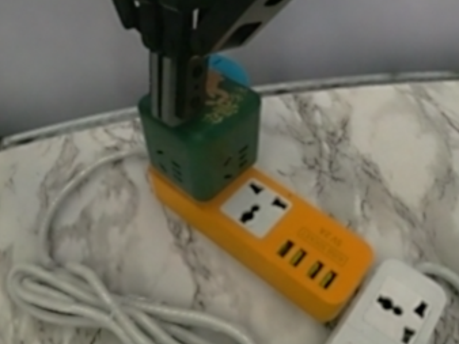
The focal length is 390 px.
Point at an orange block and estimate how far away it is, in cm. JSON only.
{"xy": [281, 234], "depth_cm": 23.2}
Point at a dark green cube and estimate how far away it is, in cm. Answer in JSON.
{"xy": [213, 133], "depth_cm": 20.0}
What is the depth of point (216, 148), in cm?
20.9
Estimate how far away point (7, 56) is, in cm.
32.0
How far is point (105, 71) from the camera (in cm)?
36.4
